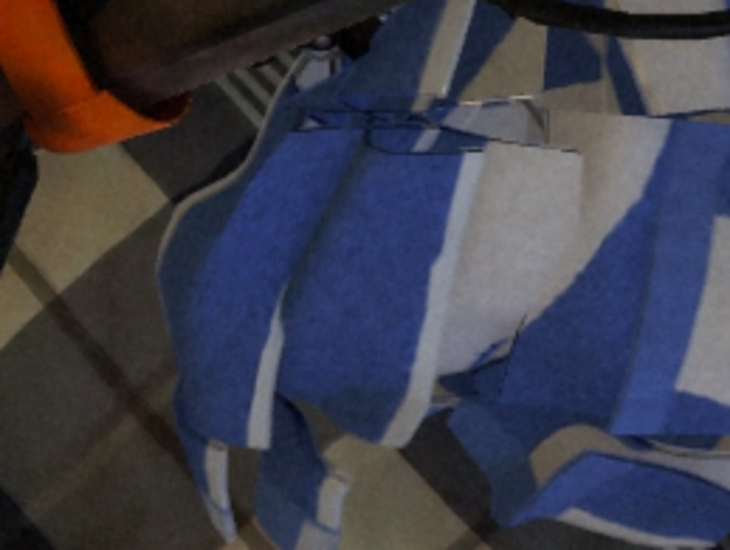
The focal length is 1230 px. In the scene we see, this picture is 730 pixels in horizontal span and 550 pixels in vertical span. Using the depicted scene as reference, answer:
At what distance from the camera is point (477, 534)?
60.9cm

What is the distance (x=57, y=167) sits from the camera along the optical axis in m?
0.666

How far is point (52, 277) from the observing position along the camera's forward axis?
653 millimetres

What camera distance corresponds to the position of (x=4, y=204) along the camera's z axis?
0.754 feet
